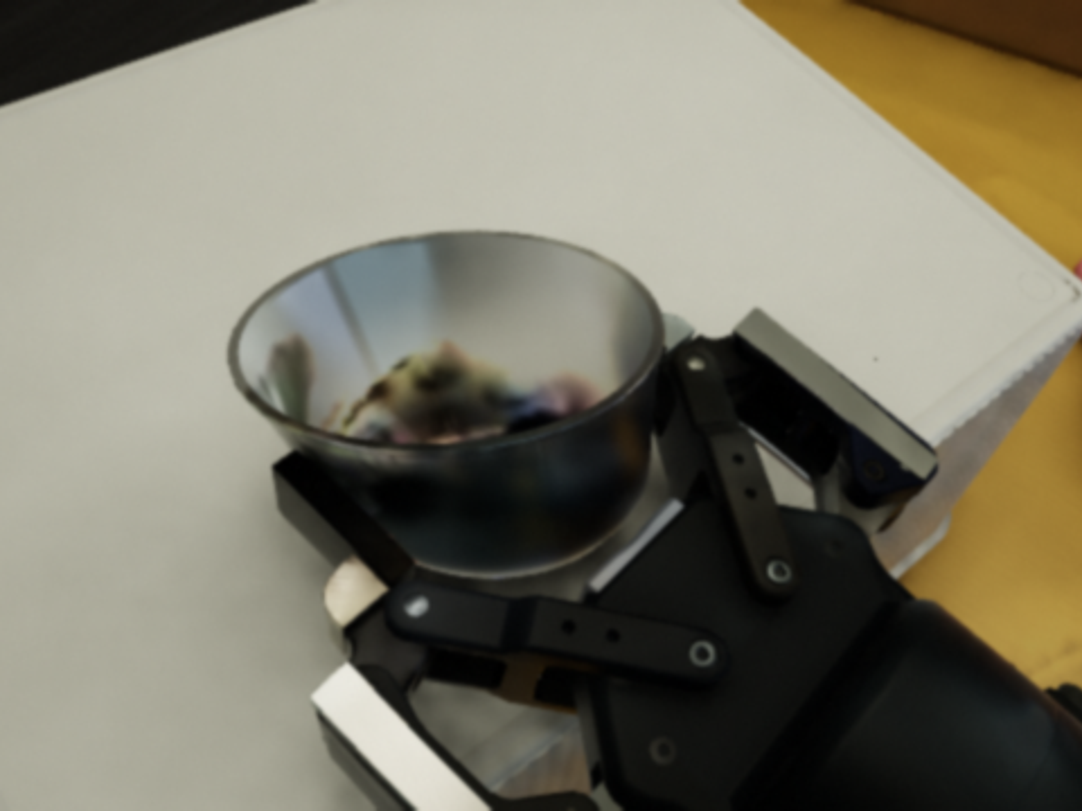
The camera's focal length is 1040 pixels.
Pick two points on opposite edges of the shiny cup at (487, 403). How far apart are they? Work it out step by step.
Physical size: about 8.9 cm
Opposite edges: (230, 373), (653, 423)
Size in the image = sqrt((653 - 230)^2 + (423 - 373)^2) = 426 px
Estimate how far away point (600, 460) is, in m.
0.219
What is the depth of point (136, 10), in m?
1.702
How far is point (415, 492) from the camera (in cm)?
21.1
